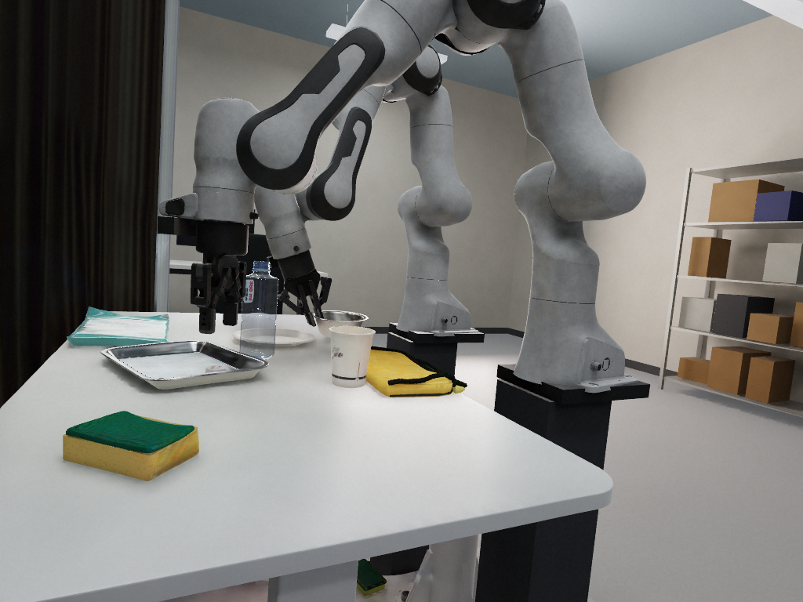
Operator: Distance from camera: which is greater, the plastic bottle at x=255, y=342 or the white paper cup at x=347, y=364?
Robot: The plastic bottle
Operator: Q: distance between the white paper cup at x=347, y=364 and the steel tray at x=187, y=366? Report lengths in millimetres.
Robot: Around 277 mm
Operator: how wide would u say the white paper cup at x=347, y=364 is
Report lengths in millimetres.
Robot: Around 60 mm
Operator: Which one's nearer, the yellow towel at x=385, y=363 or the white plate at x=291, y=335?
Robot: The yellow towel
